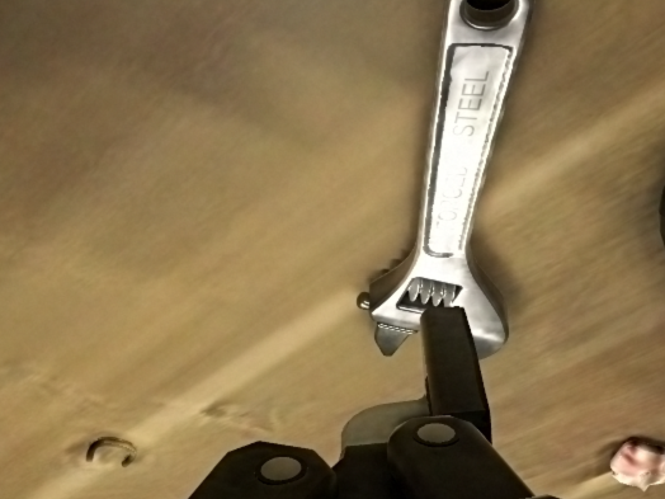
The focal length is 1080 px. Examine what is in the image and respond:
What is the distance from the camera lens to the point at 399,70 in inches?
9.21

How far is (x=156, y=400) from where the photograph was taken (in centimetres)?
37.3

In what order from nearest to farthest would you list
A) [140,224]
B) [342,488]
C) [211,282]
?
1. [342,488]
2. [140,224]
3. [211,282]

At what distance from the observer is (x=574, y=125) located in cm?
24.6

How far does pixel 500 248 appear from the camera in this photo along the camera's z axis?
0.288 meters

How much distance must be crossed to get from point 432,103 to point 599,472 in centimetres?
22.5

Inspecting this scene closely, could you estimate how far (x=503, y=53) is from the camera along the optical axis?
22.0cm

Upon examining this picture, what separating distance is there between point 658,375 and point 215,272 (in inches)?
5.76

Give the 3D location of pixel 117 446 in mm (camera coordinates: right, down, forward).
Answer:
(-79, 73, 400)

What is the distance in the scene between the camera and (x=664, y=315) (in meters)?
0.314

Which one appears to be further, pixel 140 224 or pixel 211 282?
pixel 211 282

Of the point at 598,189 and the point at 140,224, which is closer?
the point at 598,189

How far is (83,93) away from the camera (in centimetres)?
24.4

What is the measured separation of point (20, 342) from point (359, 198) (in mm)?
133

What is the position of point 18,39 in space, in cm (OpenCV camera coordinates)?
(-6.7, -4.5, 23.1)

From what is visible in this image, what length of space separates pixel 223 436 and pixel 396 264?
0.131 m

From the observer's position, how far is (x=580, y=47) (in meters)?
0.226
